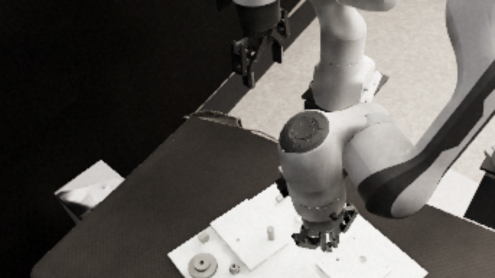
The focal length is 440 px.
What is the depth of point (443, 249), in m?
0.92
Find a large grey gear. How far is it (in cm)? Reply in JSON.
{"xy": [198, 270], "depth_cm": 89.9}
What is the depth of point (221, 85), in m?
2.57
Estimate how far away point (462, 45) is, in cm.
50.5
